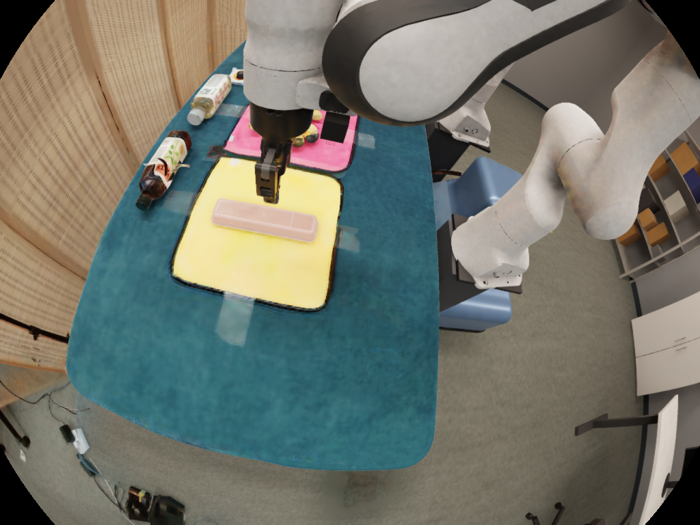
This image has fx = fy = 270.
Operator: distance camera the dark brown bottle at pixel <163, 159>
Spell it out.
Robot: seventeen inches
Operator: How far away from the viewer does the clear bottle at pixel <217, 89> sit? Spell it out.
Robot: twenty-one inches
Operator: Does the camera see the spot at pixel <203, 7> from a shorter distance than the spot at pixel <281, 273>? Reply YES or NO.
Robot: NO
